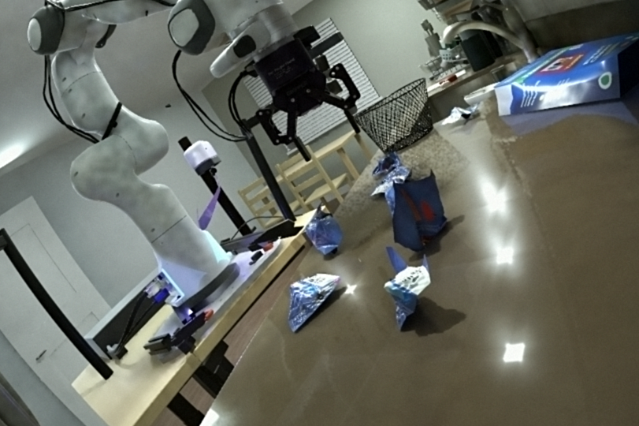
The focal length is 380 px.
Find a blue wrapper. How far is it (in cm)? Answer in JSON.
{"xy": [325, 226], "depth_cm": 46.4}
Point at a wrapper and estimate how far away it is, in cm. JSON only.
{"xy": [302, 292], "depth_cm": 36.9}
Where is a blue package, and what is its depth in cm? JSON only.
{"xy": [622, 53], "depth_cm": 37.7}
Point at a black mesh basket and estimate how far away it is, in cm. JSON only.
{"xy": [424, 133], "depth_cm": 80.7}
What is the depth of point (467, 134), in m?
0.624
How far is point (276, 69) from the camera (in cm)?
44.8
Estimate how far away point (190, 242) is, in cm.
73.2
